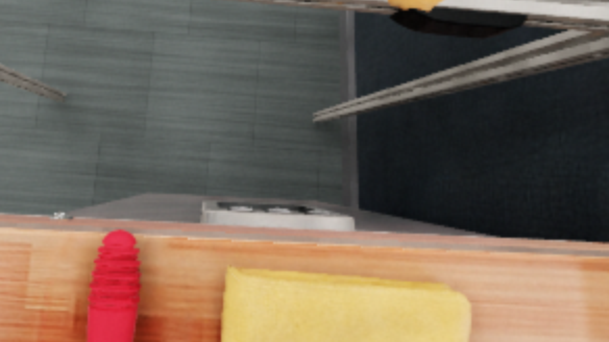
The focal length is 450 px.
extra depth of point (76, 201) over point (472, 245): 64.4 cm.
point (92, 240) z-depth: 21.5 cm.
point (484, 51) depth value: 54.5 cm.
